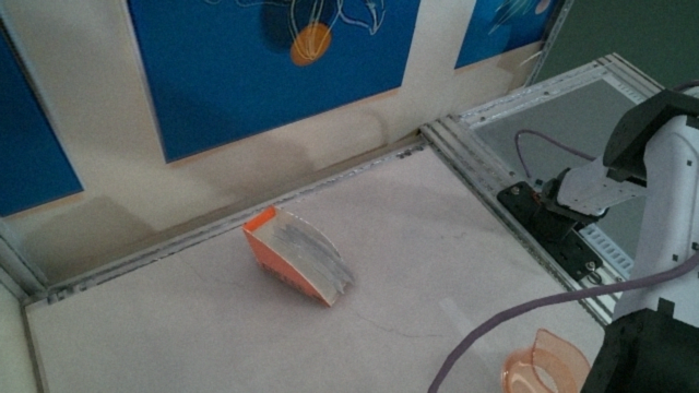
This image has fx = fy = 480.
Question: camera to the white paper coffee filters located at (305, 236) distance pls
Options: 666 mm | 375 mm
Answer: 666 mm

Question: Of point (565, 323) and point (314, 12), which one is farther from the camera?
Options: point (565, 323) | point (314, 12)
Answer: point (565, 323)

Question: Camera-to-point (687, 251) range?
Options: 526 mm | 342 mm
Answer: 342 mm

